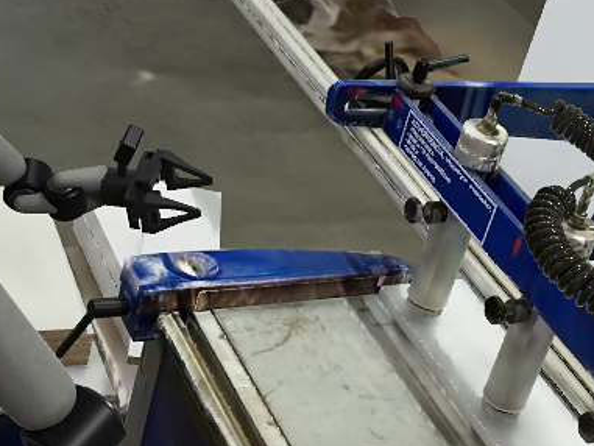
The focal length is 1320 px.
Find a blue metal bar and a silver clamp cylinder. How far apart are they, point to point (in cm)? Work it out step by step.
Blue metal bar: at (267, 281), depth ≈ 163.7 cm
Silver clamp cylinder: at (519, 346), depth ≈ 150.1 cm
Offset across the image ≈ 31.3 cm
Depth offset = 163.7 - 150.1 = 13.6 cm
Distance = √(offset across the image² + depth offset²) = √(31.3² + 13.6²) = 34.1 cm
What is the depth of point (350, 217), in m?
3.547
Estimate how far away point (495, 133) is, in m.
1.574
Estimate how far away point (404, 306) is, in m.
1.712
